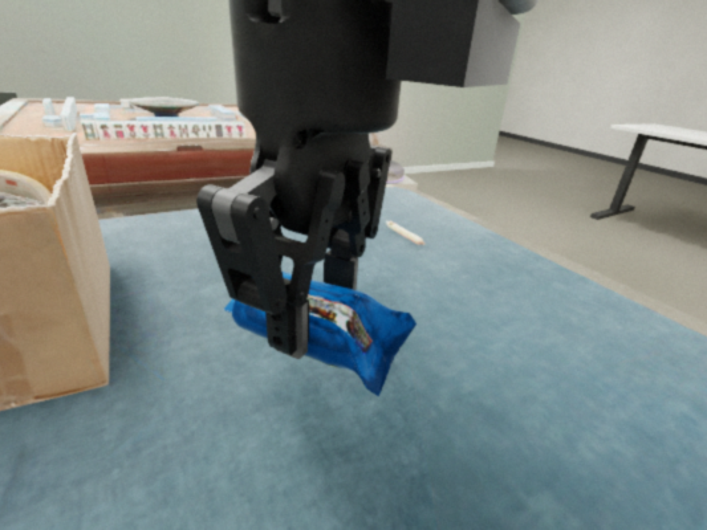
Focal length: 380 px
The depth of the mahjong tiles near column 173, row 131 is 117.9 cm.
Of point column 45, row 359 and point column 381, row 43, the camera is farther from point column 45, row 359.
Measured from the camera, the closer of the blue snack packet near column 365, row 343 and point column 316, row 139 is point column 316, row 139.
Judging by eye, point column 252, row 227 is 14.7 cm from the camera.
In the real scene, the blue snack packet near column 365, row 343 and the mahjong tiles near column 173, row 131 are separated by 118.8 cm, point to point.
Ranking point column 445, row 61 and point column 27, row 282 by depth, the farther comes out as point column 27, row 282.
The straight-line distance between point column 45, row 359 and point column 27, row 282 is 6.6 cm.
